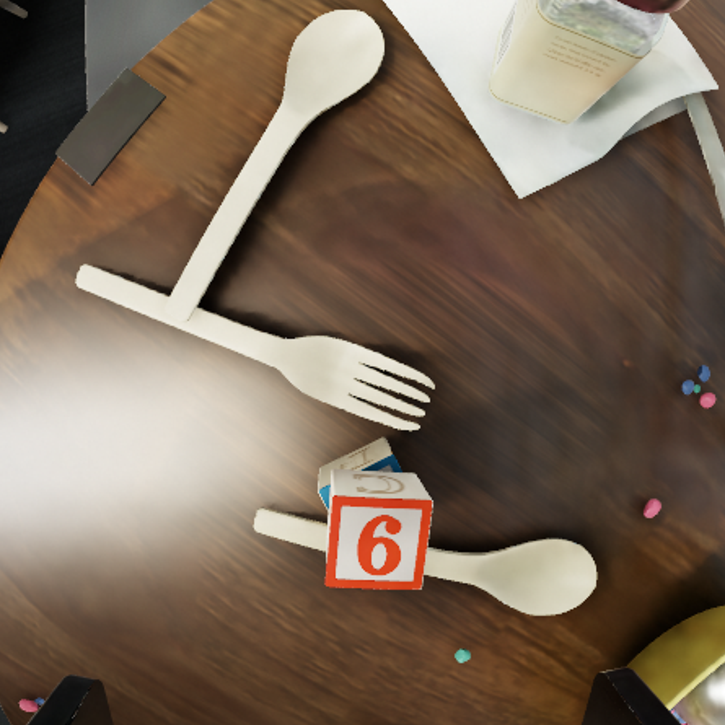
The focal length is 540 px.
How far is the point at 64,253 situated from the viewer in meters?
0.201

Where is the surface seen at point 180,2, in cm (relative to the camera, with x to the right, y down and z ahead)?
(-35.1, -69.5, 83.3)

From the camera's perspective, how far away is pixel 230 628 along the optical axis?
0.213 m

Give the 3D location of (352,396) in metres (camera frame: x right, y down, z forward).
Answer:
(-0.004, 0.013, 0.204)

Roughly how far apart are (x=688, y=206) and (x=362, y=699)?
27.2 cm

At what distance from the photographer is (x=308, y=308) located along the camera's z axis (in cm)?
20.6

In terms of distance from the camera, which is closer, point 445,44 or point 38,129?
point 445,44

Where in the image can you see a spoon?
(558,587)

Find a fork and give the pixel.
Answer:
(323, 367)

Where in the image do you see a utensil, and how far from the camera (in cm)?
(326, 43), 19.7 cm

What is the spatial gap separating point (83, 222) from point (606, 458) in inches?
9.69

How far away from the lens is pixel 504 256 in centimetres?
20.8

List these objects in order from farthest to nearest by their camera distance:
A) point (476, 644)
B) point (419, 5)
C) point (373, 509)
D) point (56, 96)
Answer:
point (56, 96), point (476, 644), point (419, 5), point (373, 509)

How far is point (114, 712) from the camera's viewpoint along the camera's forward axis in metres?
0.215

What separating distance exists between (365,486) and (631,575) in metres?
0.153

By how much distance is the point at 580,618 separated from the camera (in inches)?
8.64

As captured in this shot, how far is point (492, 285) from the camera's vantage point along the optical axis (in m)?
0.209

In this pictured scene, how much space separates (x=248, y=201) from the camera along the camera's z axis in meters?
0.190

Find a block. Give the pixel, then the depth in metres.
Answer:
(359, 540), 0.150 metres

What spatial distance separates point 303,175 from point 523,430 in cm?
13.6
